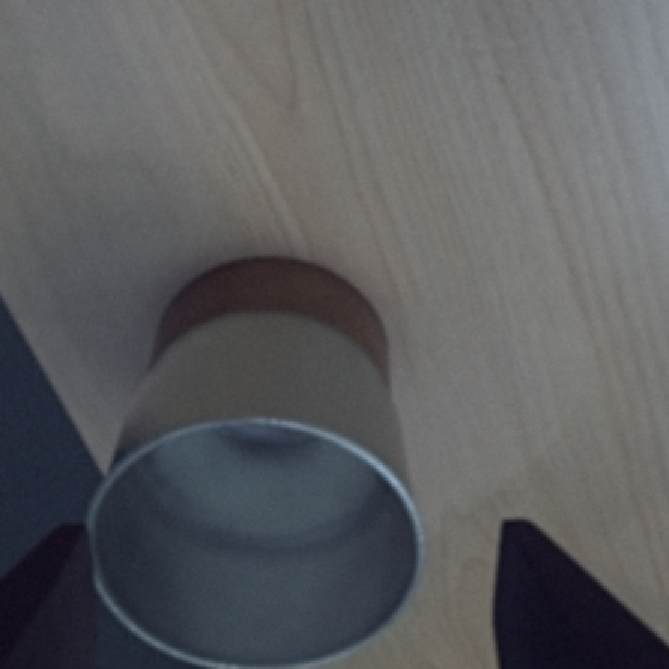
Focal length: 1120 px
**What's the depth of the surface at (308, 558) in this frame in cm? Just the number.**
31.0

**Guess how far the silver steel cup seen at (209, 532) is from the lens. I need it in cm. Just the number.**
31.3

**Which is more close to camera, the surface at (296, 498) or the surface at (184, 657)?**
surface at (184, 657)

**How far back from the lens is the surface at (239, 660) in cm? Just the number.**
28.4

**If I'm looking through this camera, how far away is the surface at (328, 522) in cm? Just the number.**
31.4

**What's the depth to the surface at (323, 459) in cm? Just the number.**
33.5

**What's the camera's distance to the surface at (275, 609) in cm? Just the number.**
29.7

